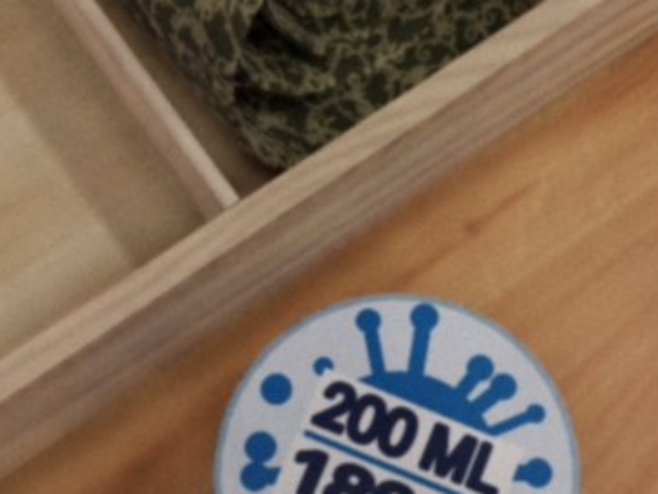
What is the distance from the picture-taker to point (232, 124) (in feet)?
0.78

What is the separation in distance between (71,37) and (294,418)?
131 mm

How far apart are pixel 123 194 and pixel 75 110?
23mm

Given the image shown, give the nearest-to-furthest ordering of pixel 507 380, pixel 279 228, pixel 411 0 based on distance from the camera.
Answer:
pixel 507 380 < pixel 279 228 < pixel 411 0

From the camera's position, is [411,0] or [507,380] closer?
[507,380]

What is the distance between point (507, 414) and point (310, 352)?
3.4 centimetres

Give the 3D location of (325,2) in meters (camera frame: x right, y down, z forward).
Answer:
(-0.001, -0.055, 0.275)

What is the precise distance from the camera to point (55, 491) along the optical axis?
26.0 centimetres

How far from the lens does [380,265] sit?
0.900 feet

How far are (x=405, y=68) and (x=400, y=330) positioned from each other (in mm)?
101

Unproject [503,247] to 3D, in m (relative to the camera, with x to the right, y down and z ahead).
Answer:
(0.041, 0.000, 0.275)

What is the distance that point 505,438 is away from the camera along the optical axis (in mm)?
192

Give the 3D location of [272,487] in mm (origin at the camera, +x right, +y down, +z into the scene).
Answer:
(-9, 39, 190)

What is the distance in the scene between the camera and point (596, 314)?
0.888 ft

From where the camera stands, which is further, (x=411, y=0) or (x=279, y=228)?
(x=411, y=0)

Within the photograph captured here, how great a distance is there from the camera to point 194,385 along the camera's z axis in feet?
0.88

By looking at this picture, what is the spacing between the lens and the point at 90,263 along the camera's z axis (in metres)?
0.27

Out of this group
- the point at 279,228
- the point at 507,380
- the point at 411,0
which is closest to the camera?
the point at 507,380

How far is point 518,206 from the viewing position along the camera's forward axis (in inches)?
10.95

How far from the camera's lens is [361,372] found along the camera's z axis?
195mm

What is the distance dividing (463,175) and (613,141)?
1.46 inches

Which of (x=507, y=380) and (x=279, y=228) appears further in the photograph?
(x=279, y=228)

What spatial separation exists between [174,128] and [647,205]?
11.6cm
